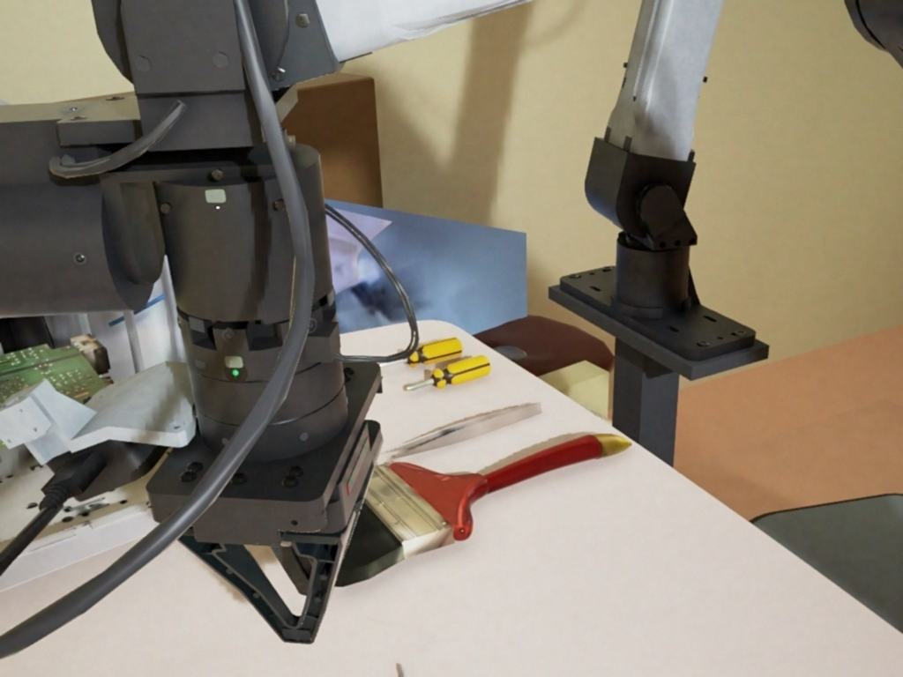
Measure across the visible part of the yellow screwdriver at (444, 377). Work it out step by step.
Actual size ≈ 7.1 cm
Endpoints: (406, 389), (490, 363)
Size in pixels = √((490 − 406)² + (389 − 363)²) = 88 px
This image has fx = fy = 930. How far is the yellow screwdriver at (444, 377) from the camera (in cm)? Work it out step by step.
Distance from the camera = focal length × actual size ÷ size in pixels = 930 × 7.1 ÷ 88 = 75.0 cm
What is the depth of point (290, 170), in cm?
26.0
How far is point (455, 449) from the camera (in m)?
0.64
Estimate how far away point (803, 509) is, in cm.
91.3
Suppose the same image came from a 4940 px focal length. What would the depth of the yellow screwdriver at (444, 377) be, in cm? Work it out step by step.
Distance from the camera = focal length × actual size ÷ size in pixels = 4940 × 7.1 ÷ 88 = 398.6 cm
